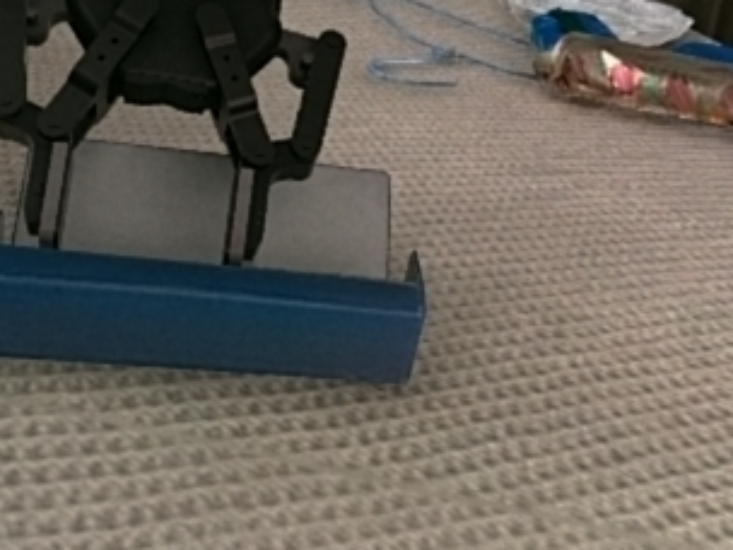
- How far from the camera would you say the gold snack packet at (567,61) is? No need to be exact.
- roughly 84 cm
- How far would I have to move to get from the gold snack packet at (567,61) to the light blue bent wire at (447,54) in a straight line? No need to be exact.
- roughly 9 cm
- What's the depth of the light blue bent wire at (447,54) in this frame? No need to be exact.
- roughly 89 cm
